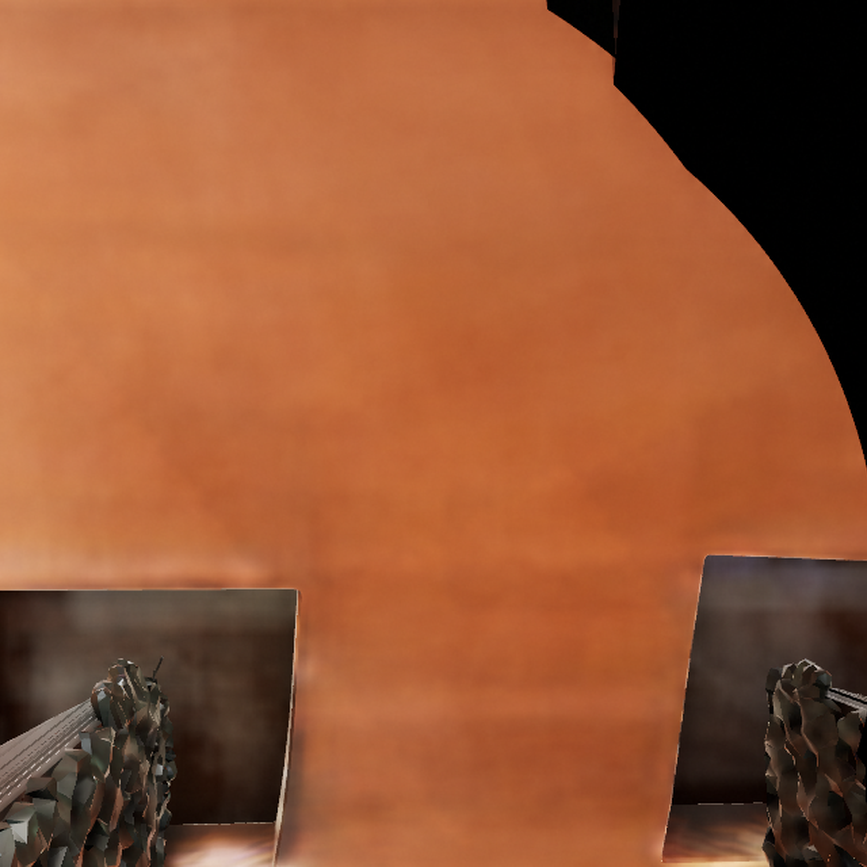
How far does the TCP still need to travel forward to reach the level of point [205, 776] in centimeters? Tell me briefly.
2.2 cm ahead.
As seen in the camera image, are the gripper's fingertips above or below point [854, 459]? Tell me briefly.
The gripper's fingertips appear below point [854, 459] in the camera image.
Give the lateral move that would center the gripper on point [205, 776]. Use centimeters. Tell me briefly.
3.0 cm to the left, approximately.
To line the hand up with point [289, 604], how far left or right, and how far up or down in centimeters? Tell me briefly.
Approximately 1.8 cm to the left and 0.3 cm up.
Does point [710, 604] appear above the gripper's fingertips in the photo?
Yes.
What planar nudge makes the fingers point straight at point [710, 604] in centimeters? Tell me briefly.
3.4 cm to the right and 0.3 cm up.
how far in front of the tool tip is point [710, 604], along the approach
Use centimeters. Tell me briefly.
About 2.3 cm, forward only.
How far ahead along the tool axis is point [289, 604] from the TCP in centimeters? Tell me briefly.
Around 2.2 cm to go.
